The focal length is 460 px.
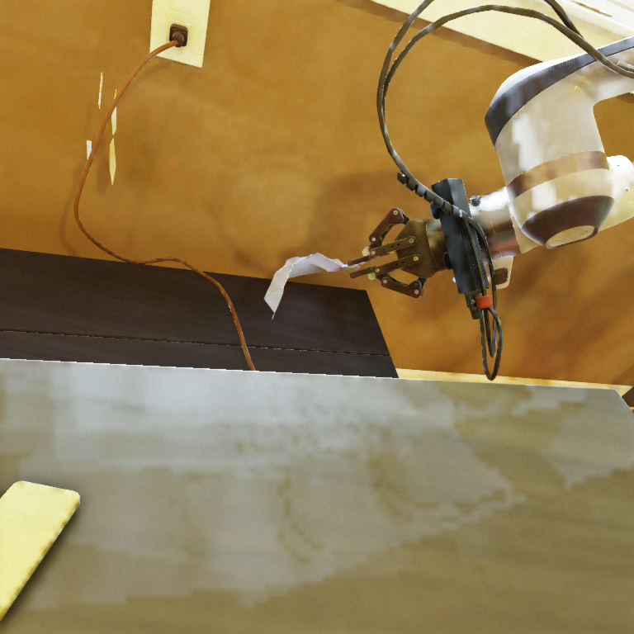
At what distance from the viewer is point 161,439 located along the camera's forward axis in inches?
10.65

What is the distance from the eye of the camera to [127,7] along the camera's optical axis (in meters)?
0.629

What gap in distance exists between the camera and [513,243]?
22.08 inches

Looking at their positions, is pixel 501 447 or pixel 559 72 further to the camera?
pixel 559 72

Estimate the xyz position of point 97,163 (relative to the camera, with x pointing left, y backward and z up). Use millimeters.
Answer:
(369, -773, 259)

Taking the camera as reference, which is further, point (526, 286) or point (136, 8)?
point (526, 286)

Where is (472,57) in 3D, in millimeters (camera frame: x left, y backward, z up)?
(-253, -747, 422)

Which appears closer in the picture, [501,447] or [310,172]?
[501,447]

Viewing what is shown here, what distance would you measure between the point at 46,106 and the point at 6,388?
24.12 inches

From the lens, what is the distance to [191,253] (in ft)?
3.054

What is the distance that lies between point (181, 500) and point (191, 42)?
25.86 inches

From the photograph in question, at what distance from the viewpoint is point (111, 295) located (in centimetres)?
72.2

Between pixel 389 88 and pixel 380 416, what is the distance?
62.6 cm

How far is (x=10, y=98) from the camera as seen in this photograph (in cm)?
68.5

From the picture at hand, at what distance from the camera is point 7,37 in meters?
0.632

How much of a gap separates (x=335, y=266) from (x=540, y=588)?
482 mm

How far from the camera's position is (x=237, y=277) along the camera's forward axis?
0.845 meters
